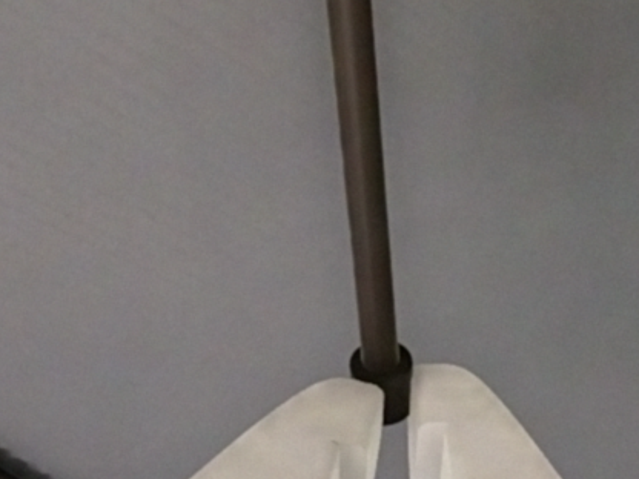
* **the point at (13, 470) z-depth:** 0.132 metres.
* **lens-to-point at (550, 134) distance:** 0.109 metres.
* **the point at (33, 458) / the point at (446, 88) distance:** 0.069 metres.
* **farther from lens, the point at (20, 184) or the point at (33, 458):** The point at (33, 458).
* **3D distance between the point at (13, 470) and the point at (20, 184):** 0.043 metres.
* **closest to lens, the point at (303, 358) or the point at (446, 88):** The point at (446, 88).
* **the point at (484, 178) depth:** 0.111 metres.
